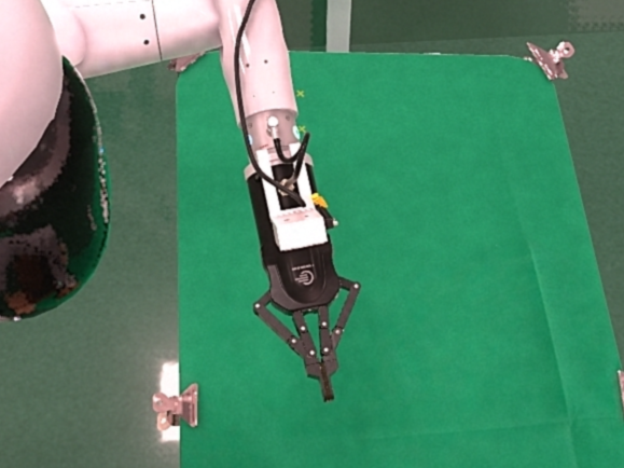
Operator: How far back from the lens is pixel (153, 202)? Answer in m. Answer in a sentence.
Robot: In camera coordinates, pixel (153, 202) has a depth of 2.71 metres.
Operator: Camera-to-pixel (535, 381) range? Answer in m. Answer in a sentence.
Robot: The depth of pixel (535, 381) is 1.62 metres.
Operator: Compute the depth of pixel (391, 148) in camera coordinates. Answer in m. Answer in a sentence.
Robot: The estimated depth of pixel (391, 148) from the camera is 1.85 metres.
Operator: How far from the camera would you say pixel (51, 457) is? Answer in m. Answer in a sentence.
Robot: The distance from the camera to pixel (51, 457) is 2.34 metres.
